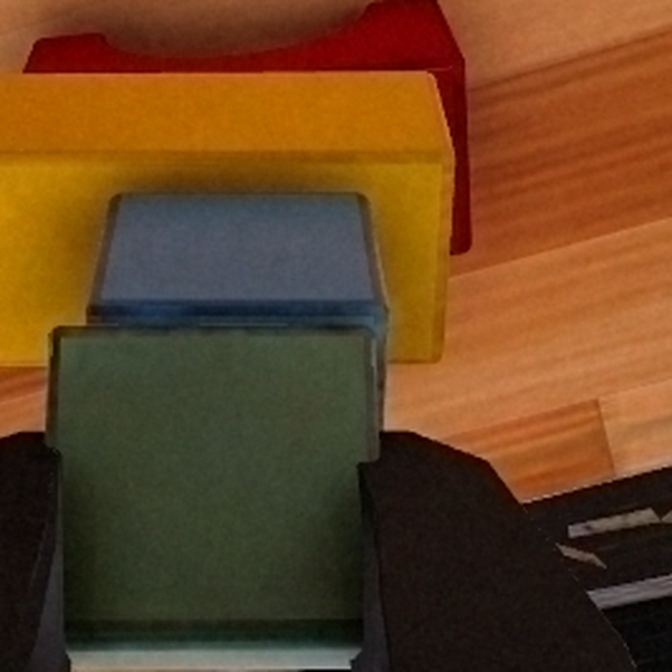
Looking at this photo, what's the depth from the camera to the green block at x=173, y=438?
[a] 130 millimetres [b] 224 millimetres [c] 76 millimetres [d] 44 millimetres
a
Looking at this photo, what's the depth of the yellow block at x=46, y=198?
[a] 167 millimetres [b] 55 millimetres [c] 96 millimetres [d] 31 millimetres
a
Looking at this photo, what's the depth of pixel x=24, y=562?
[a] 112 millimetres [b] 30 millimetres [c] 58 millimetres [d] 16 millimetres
a
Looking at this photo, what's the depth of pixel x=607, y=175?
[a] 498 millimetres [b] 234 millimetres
b
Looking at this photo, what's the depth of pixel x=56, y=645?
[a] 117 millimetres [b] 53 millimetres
a
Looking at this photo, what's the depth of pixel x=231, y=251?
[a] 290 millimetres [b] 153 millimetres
b
